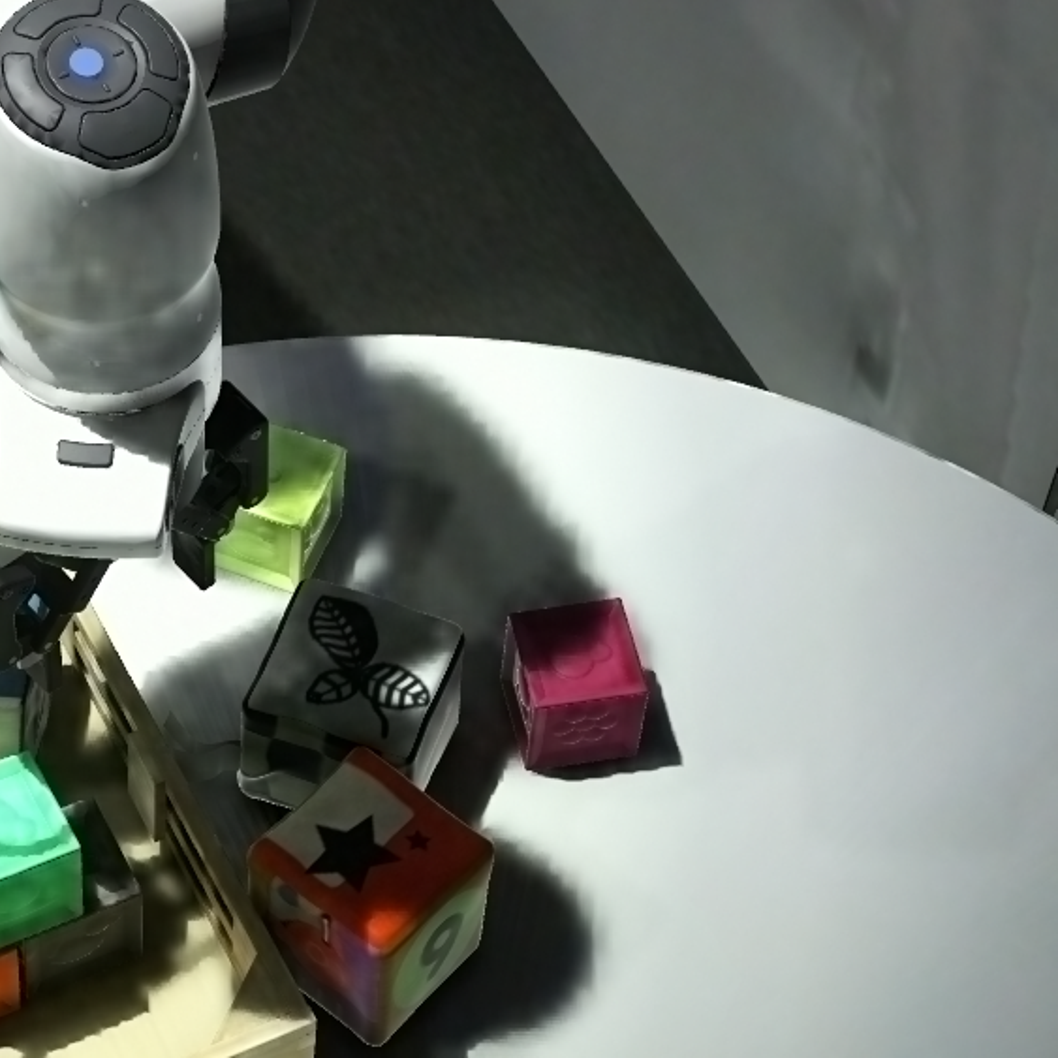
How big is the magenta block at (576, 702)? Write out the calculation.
True size: about 7.5 cm
Edges: (562, 605), (585, 762)
Size in pixels = sqrt((585 - 562)^2 + (762 - 605)^2) = 159 px
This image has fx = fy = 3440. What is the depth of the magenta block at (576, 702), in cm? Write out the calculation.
Depth = focal length * true size / size in pixels = 3440 * 7.5 / 159 = 162.3 cm
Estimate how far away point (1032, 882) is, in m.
1.572
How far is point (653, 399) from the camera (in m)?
1.733
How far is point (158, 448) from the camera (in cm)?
126.3
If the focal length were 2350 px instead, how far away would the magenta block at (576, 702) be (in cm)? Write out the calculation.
Depth = focal length * true size / size in pixels = 2350 * 7.5 / 159 = 110.8 cm
